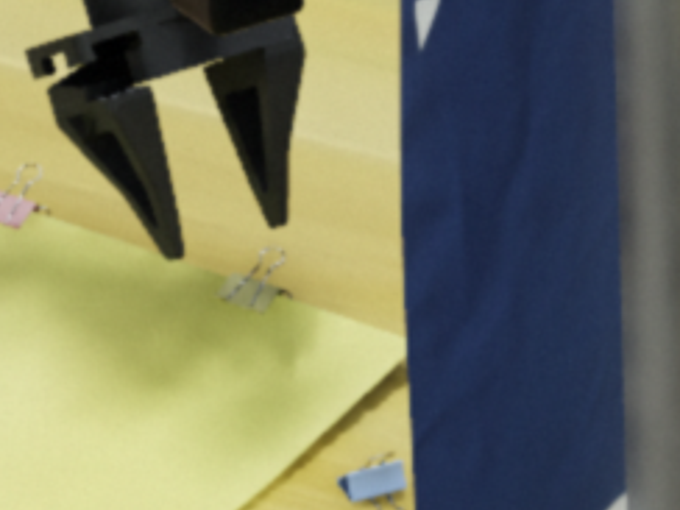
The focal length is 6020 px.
I want to know how far the pale yellow binder clip @ (243, 288) is from the camera.
A) 2.58 metres
B) 11.55 metres
C) 5.46 metres
A) 2.58 metres
I want to know how far the yellow paper sheet @ (34, 399) is from the camera.
A) 0.45 metres
B) 0.81 metres
C) 1.43 metres
D) 2.54 metres
D) 2.54 metres
I want to know how far the blue binder clip @ (383, 472) is from the camera.
A) 1.62 metres
B) 3.76 metres
C) 2.47 metres
C) 2.47 metres
I want to know how far pixel (143, 436) is from the camera.
A) 1.30 metres
B) 0.67 metres
C) 2.51 metres
D) 0.34 metres
C) 2.51 metres
I want to know how far pixel (544, 338) is from the camera.
A) 0.95 metres
B) 1.40 metres
C) 2.06 metres
D) 3.04 metres
C) 2.06 metres
I want to know how far the pink binder clip @ (1, 210) is from the camera.
A) 10.00 metres
B) 5.15 metres
C) 1.36 metres
D) 2.65 metres
D) 2.65 metres
Find the real distance, not the image one, between the yellow paper sheet @ (34, 399) and the pink binder clip @ (1, 210).
A) 0.29 metres
B) 0.14 metres
B) 0.14 metres
How far is pixel (32, 227) from where the picture was taken?
A) 1.61 metres
B) 2.64 metres
C) 0.98 metres
B) 2.64 metres
